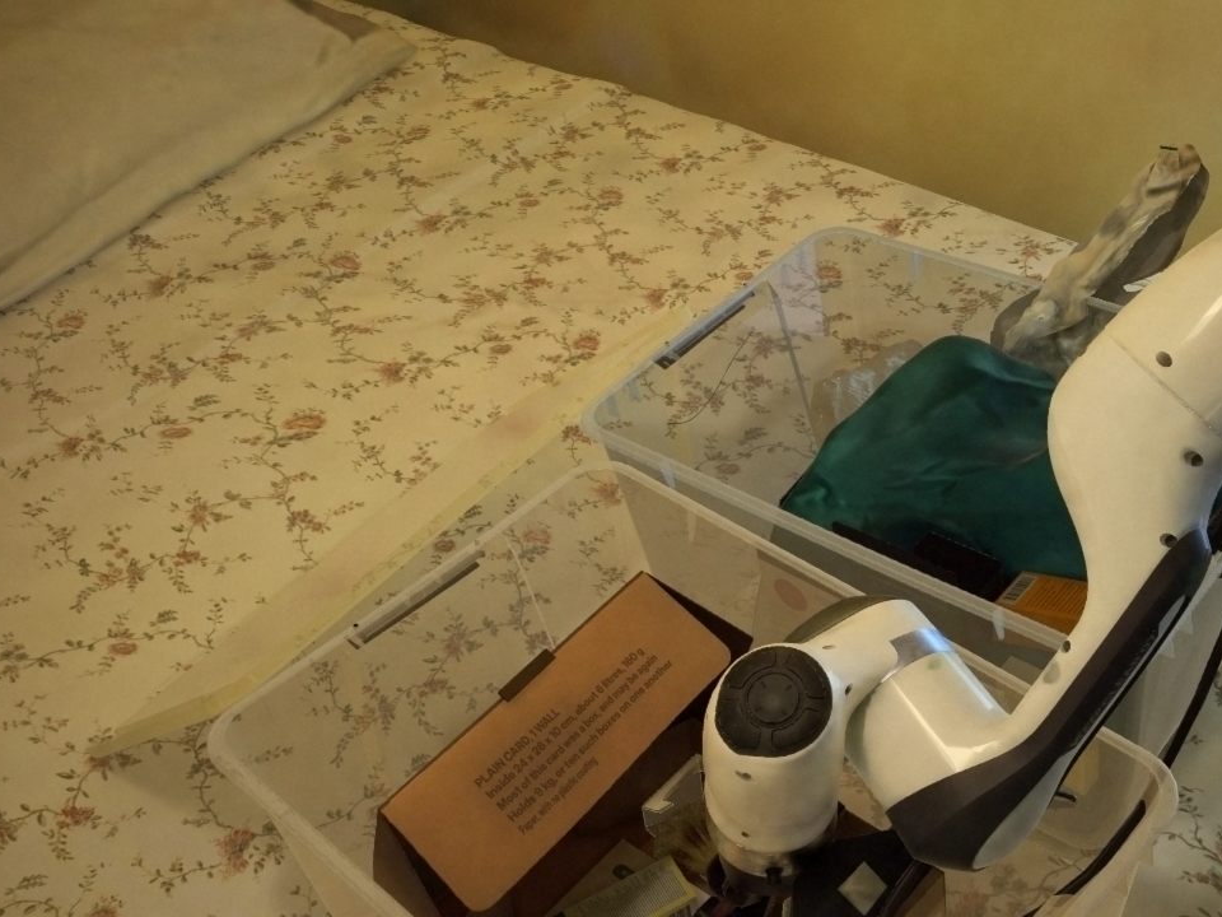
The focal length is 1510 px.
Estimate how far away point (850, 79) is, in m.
2.328
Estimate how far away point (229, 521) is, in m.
1.556
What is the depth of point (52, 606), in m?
1.468
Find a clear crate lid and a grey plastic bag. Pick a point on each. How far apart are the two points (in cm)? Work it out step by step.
Clear crate lid: at (298, 611), depth ≈ 120.2 cm
Grey plastic bag: at (1164, 187), depth ≈ 131.0 cm
Gap across the image ≈ 80.3 cm
Depth gap = 131.0 - 120.2 = 10.8 cm
Total distance = √(gap across the image² + depth gap²) = √(80.3² + 10.8²) = 81.0 cm
